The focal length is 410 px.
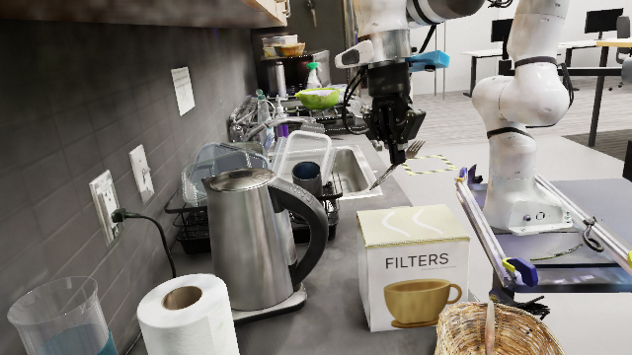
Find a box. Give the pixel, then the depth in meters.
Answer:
(414,270), 0.620 meters

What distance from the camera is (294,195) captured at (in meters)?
0.67

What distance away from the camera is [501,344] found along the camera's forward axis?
0.59m

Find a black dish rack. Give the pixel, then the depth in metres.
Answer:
[191, 245], 0.926 metres

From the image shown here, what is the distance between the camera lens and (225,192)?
0.65 m

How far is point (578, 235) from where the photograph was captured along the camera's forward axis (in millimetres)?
1022

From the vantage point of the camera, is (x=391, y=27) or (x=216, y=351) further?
(x=391, y=27)

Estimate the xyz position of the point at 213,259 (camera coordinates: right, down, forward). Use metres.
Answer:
(-0.178, 0.144, 0.715)

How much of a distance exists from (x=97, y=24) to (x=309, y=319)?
2.086 ft

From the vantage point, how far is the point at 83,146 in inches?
25.08

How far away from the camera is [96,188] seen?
652mm

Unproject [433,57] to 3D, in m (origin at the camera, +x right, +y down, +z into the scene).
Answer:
(0.202, -0.207, 0.706)

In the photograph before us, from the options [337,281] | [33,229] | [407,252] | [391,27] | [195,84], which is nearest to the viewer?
[33,229]

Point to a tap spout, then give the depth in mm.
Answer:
(254, 129), 1361 mm

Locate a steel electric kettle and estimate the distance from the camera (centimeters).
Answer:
(267, 282), 69.5 centimeters

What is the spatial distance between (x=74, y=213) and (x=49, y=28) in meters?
0.27

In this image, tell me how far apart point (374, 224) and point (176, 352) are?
36.0 centimetres

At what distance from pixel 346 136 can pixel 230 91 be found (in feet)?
2.12

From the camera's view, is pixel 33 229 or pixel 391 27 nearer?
pixel 33 229

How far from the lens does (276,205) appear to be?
681 mm

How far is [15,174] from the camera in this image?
0.48 meters
